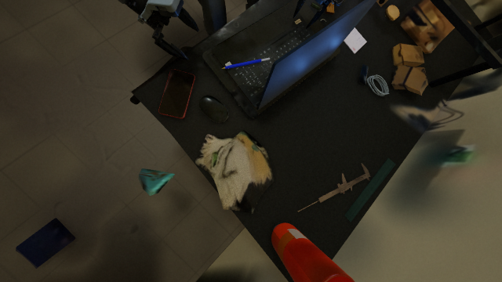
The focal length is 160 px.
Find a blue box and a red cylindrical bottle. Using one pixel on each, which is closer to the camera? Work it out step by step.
Blue box: at (38, 251), depth ≈ 93.2 cm
Red cylindrical bottle: at (311, 261), depth ≈ 30.7 cm
Comparison: 30.7 < 93.2
Closer: red cylindrical bottle
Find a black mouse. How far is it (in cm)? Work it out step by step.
Location: (209, 102)
Opposite edges: (202, 97), (225, 120)
Size in pixels = √((225 − 202)² + (120 − 97)²) = 33 px
Actual size ≈ 9.8 cm
Depth = focal length × actual size ÷ size in pixels = 160 × 9.8 ÷ 33 = 47.5 cm
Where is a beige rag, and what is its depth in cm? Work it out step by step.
Location: (244, 178)
Opposite edges: (218, 137), (257, 201)
Size in pixels = √((257 − 218)² + (201 − 137)²) = 75 px
Actual size ≈ 23.4 cm
Depth = focal length × actual size ÷ size in pixels = 160 × 23.4 ÷ 75 = 49.9 cm
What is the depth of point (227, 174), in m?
0.48
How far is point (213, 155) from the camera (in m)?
0.49
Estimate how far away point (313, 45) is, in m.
0.35
